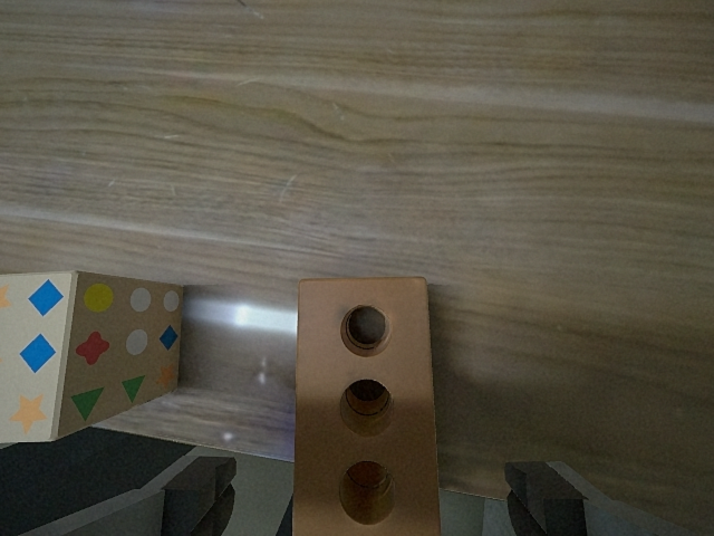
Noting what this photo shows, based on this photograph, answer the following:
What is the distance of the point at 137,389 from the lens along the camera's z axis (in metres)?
0.12

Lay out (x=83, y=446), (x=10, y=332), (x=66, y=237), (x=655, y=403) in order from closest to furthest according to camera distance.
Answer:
1. (x=10, y=332)
2. (x=655, y=403)
3. (x=66, y=237)
4. (x=83, y=446)

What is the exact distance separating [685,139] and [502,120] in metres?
0.10

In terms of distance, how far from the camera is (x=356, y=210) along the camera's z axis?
15.1 centimetres

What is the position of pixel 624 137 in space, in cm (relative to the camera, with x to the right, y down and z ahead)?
(15.5, -7.6, 15.1)

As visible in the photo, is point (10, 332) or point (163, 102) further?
point (163, 102)

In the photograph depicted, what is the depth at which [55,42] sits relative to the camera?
0.592 feet

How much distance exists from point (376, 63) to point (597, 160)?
0.14m

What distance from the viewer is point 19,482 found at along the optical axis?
0.38 metres

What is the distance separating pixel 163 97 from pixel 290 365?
189mm

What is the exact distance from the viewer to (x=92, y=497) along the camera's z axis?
461mm

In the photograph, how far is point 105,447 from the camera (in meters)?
0.48

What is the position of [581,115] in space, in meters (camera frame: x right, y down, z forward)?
(0.134, -0.091, 0.155)

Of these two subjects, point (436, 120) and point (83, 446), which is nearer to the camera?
point (436, 120)

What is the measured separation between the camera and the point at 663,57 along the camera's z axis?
0.16 metres

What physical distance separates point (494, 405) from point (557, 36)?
0.23 metres

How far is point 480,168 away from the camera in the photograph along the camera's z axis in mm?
152
